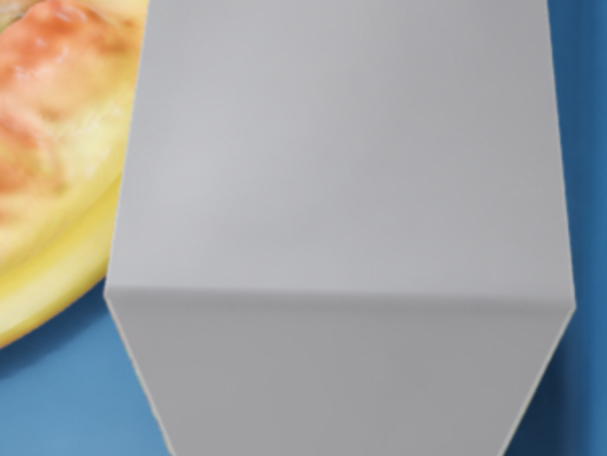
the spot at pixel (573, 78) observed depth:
255 millimeters
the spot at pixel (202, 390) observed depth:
144 millimeters
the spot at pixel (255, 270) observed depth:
164 millimeters
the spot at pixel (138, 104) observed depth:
181 millimeters
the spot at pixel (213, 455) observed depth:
133 millimeters
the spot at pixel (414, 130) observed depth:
177 millimeters
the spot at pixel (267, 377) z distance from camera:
146 millimeters
